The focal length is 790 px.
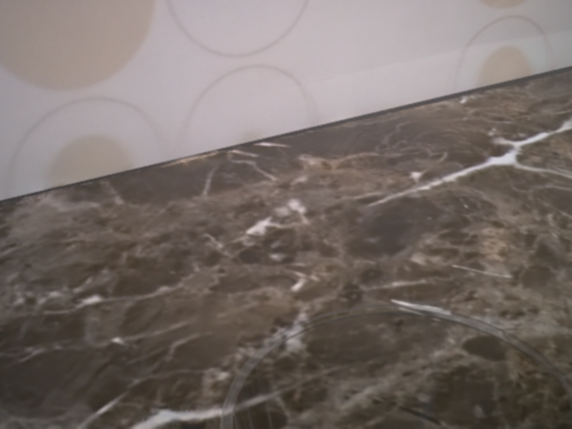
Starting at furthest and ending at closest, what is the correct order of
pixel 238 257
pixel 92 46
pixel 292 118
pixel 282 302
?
pixel 292 118, pixel 92 46, pixel 238 257, pixel 282 302

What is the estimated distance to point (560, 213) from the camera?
0.41 meters

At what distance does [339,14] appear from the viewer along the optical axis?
54.2cm

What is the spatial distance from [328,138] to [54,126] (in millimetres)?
170

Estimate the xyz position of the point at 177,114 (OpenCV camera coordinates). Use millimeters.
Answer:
(-71, -66, 514)

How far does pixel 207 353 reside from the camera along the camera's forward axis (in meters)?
0.32

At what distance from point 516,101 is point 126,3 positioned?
10.71 inches

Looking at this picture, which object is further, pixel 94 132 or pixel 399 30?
pixel 399 30

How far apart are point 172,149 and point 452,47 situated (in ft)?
0.77

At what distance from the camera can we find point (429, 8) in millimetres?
576

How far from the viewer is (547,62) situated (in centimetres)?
65.6

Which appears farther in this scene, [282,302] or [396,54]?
[396,54]

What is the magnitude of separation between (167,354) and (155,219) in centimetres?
11.2

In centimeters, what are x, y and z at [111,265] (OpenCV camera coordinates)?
(-8.4, 2.4, 37.7)

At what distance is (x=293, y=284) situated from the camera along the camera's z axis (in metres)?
0.36

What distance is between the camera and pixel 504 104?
0.54 m

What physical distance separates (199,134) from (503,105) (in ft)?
0.69

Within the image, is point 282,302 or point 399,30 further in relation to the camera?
point 399,30

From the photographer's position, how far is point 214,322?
0.34 meters

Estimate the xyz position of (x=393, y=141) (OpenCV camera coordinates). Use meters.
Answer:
(0.067, -0.046, 0.495)

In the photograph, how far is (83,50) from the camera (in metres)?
0.47

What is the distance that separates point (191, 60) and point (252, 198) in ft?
0.40

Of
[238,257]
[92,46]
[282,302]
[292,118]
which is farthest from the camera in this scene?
[292,118]
